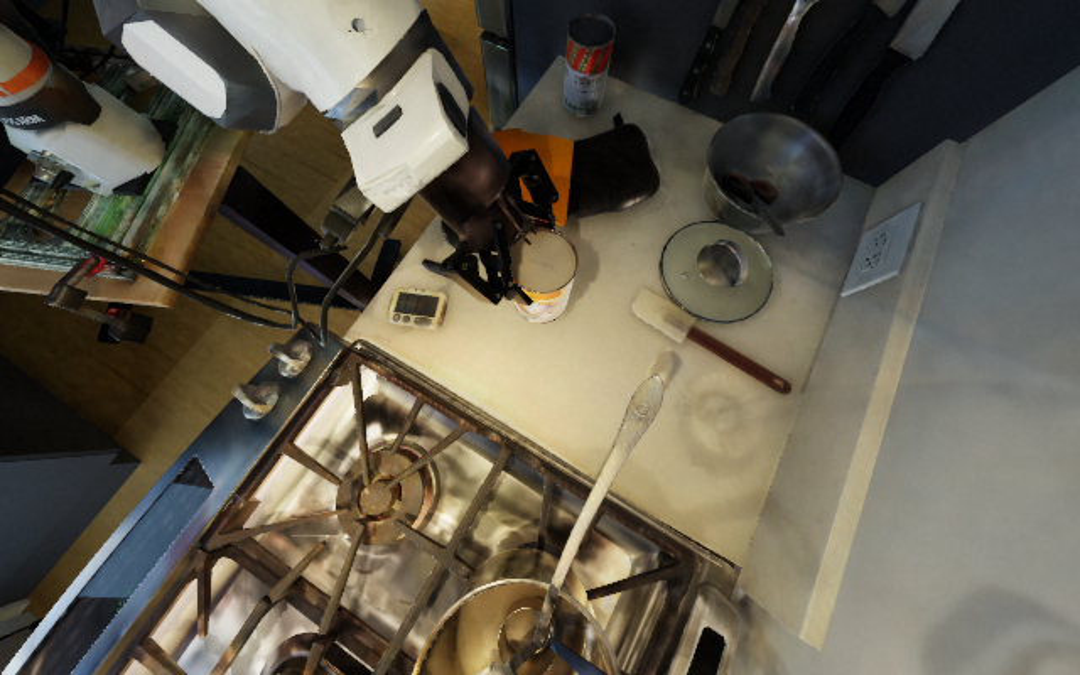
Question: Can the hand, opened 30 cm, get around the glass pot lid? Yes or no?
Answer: Yes

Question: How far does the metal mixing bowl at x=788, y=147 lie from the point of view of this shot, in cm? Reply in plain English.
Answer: The metal mixing bowl at x=788, y=147 has a depth from the camera of 50.9 cm.

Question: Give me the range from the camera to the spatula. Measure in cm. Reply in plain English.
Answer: Measured from the camera, the spatula is 47.4 cm away.

